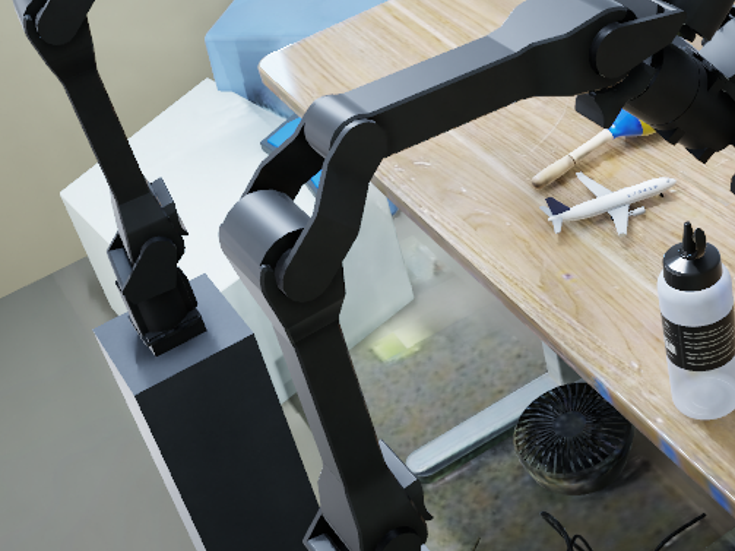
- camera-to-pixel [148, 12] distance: 3.04 metres
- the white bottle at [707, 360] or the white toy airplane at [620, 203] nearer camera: the white bottle
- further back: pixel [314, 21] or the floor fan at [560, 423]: pixel [314, 21]
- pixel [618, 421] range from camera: 2.36 metres
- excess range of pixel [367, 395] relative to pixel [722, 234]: 1.25 metres
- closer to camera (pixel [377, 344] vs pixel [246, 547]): pixel [246, 547]
